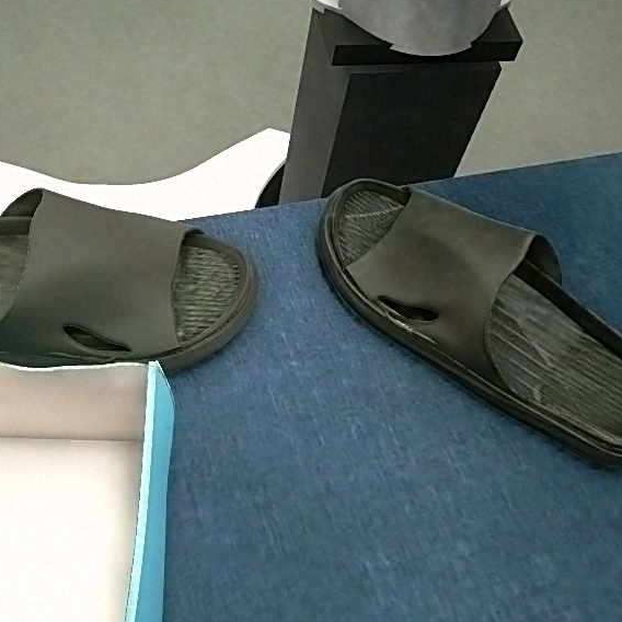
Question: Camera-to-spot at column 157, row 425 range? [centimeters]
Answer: 38.8

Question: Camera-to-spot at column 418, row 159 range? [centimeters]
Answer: 79.2

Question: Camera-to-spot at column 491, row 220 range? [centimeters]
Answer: 53.6

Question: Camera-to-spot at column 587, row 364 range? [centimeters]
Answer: 53.4

